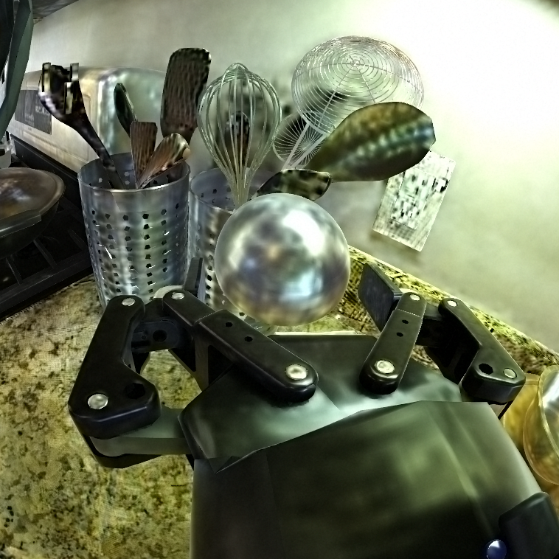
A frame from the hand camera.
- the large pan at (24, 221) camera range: 9.6in.
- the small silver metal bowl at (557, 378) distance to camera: 8.8in.
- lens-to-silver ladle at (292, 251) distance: 6.0in.
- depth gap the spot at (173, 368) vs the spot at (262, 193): 3.0in.
